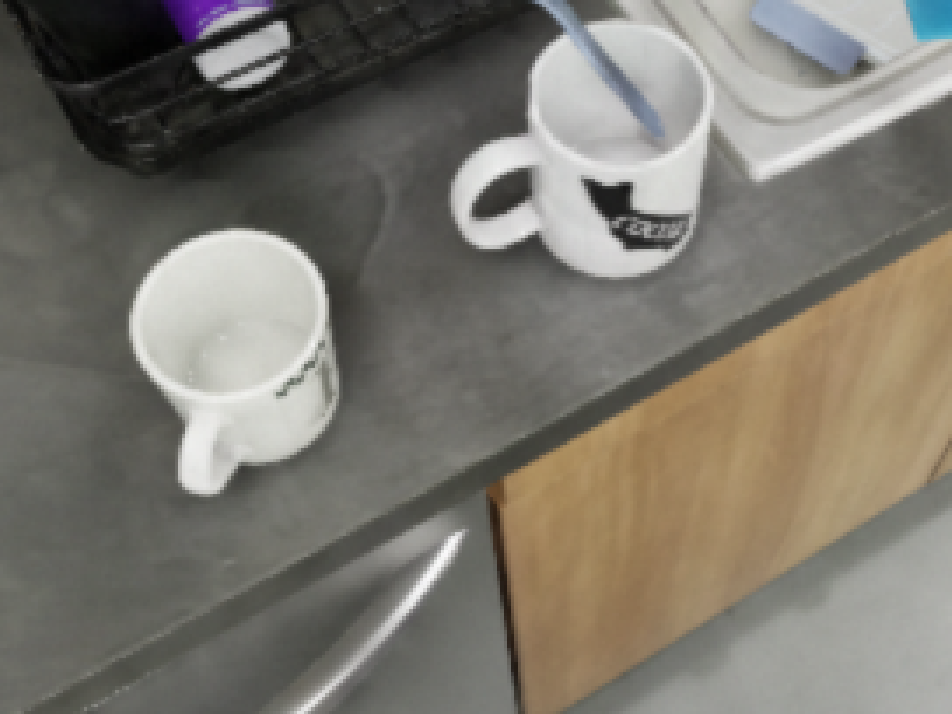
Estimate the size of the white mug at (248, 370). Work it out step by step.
Real span ~ 11.2 cm
Edge pixels: (200, 234), (279, 458)
Apparent span = sqrt((279 - 200)**2 + (458 - 234)**2) = 238 px
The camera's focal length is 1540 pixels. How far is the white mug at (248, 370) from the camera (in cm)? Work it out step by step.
Depth = focal length * real span / apparent span = 1540 * 11.2 / 238 = 72.5 cm
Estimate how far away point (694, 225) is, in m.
0.801
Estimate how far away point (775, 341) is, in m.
0.910
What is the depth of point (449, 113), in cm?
83.0
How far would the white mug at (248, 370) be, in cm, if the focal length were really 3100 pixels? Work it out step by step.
Depth = focal length * real span / apparent span = 3100 * 11.2 / 238 = 145.9 cm
